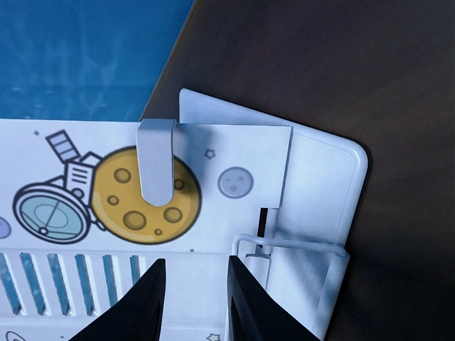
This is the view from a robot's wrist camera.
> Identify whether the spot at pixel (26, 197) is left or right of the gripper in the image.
Left.
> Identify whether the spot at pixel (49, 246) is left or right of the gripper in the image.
Left.
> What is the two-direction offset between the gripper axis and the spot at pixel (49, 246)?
Left by 0.084 meters and down by 0.019 meters.
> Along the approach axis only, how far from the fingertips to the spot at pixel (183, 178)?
0.038 meters.
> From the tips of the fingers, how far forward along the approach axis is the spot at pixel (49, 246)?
0.037 meters.
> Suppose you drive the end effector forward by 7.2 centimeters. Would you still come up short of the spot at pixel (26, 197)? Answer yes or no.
No.
